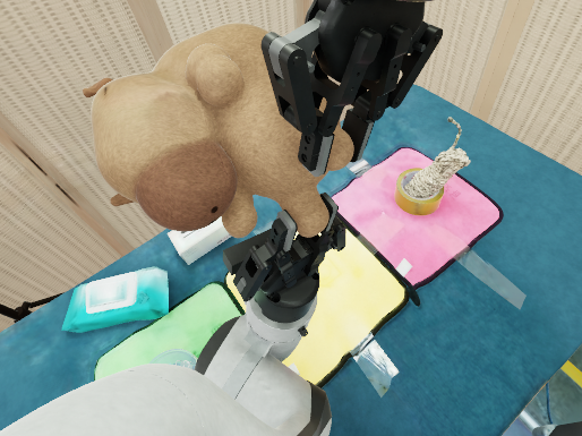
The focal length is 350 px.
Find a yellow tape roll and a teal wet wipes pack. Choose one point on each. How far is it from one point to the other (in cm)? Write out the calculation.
Yellow tape roll: pixel (403, 197), depth ≈ 78.2 cm
Teal wet wipes pack: pixel (110, 292), depth ≈ 73.2 cm
Offset in the image plane ≈ 65.4 cm
Depth offset = 78.2 − 73.2 = 5.0 cm
Straight-line distance = √(offset in the image plane² + depth offset²) = √(65.4² + 5.0²) = 65.6 cm
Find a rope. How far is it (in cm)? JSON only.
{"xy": [453, 159], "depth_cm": 70.9}
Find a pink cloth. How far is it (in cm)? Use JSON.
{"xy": [464, 205], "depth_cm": 80.5}
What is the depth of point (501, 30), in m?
1.210
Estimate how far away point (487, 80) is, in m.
1.355
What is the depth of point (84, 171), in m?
1.216
